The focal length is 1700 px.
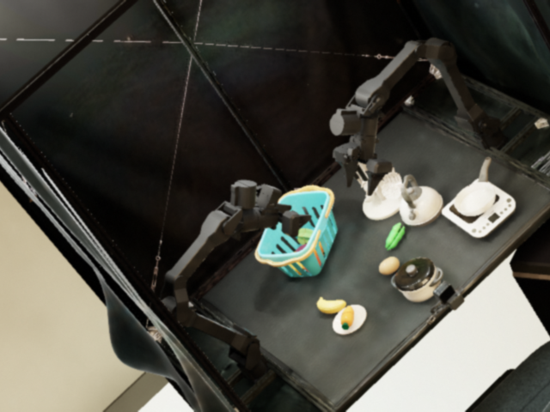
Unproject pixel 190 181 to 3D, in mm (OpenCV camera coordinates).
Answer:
(-238, -69, 4792)

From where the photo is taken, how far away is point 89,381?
5.780 meters

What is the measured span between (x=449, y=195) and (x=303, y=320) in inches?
21.02

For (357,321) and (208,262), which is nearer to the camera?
(357,321)

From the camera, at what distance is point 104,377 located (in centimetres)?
580.6

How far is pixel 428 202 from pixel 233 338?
0.662m

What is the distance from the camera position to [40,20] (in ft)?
14.387

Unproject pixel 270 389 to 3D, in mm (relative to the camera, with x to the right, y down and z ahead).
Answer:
(-13, 487, 4519)

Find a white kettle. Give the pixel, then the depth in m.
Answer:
[432,205], 4.646 m

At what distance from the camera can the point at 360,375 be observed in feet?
14.390

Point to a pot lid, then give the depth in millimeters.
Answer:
(410, 280), 4437 millimeters

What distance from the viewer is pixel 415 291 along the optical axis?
4.422m

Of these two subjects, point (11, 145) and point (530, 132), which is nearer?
point (11, 145)

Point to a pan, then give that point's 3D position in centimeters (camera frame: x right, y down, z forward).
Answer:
[482,200], at (55.6, -1.5, 456.1)

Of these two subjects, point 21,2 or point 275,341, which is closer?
point 21,2

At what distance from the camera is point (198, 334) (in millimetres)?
4820

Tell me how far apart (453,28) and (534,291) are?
78.3 centimetres

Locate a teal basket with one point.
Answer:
(320, 233)

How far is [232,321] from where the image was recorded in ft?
15.670

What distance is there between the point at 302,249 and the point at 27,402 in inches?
53.91

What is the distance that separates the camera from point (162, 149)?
4707mm
